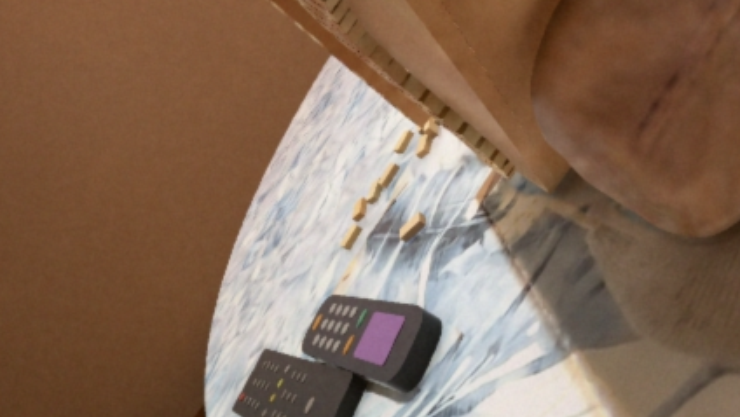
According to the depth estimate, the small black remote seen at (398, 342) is 31.7cm from the camera.
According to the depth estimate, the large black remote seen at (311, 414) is 36.1cm from the camera.
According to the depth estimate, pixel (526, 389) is 24.2cm from the camera.
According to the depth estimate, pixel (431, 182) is 42.7cm from the camera.
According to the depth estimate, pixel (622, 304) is 22.3cm from the camera.
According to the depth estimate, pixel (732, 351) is 17.7cm from the camera.
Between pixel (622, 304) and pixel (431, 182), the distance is 21.7cm.
